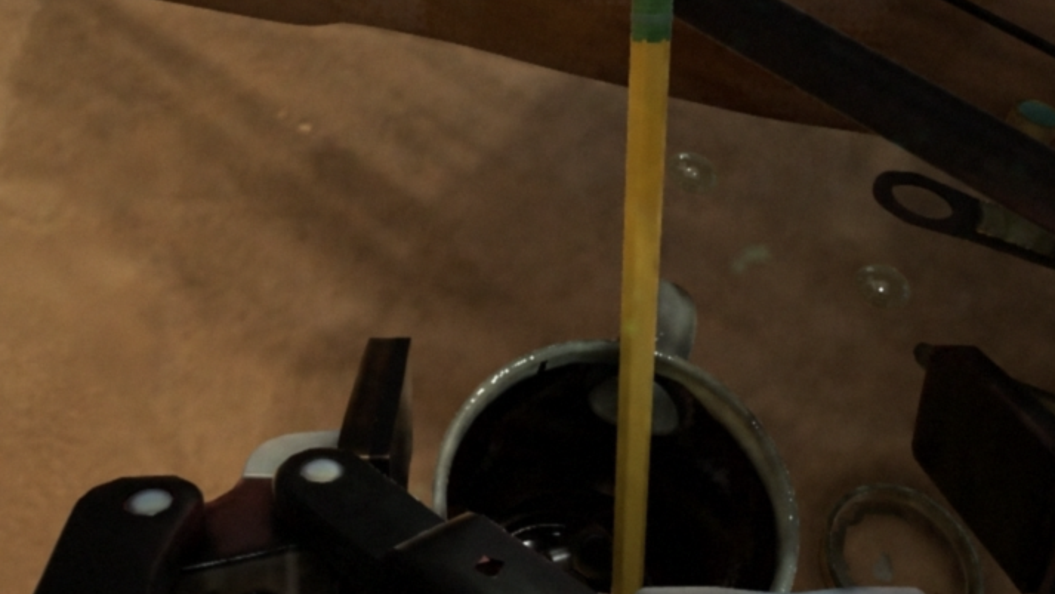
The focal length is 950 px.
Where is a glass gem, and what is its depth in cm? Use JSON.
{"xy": [890, 292], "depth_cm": 33.1}
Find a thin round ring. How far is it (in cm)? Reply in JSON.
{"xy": [969, 582], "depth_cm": 27.4}
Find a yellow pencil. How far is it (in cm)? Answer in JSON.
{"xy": [647, 2], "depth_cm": 17.3}
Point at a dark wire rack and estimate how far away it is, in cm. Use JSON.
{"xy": [999, 157], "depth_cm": 18.2}
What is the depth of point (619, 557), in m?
0.224
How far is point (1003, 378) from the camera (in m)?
0.145
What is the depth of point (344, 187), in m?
0.336
